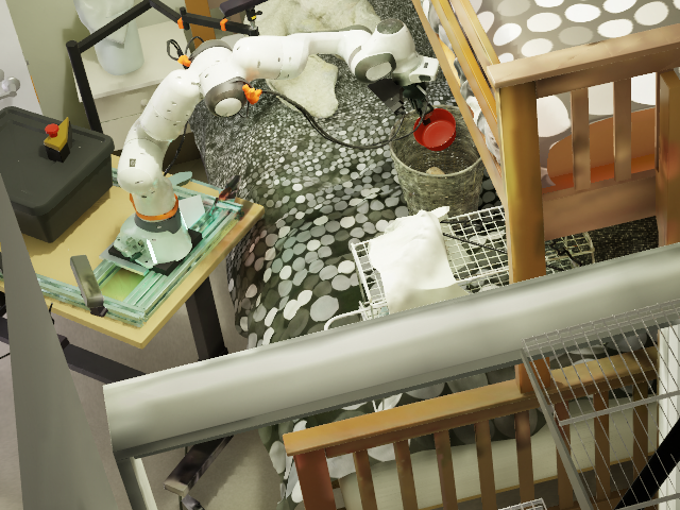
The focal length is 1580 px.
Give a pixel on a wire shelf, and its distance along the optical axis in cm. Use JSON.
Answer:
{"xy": [355, 256], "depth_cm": 386.8}

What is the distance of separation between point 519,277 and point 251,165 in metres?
1.514

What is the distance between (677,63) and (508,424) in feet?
3.597

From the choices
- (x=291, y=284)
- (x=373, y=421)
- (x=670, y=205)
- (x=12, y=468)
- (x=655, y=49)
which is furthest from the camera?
(x=12, y=468)

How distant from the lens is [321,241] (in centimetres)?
442.8

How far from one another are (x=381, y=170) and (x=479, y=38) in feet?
4.428

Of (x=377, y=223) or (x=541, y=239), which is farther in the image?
(x=377, y=223)

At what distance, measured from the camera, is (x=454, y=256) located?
399.7 centimetres

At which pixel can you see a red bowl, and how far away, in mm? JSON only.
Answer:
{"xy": [443, 125], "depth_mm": 4299}

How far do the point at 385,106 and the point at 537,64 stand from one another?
5.650 ft

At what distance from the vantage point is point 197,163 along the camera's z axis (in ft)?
19.301

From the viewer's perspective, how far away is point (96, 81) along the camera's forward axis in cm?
528.5

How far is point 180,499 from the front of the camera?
4812 mm

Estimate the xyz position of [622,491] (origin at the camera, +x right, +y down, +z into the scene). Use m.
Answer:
(0.729, 0.611, 4.088)

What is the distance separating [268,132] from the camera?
15.908ft

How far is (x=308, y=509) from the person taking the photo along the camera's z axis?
384.1 centimetres

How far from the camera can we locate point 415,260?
3739 mm

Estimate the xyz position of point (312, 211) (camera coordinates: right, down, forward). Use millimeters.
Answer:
(-78, -124, 4541)

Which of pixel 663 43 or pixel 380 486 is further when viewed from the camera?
pixel 380 486
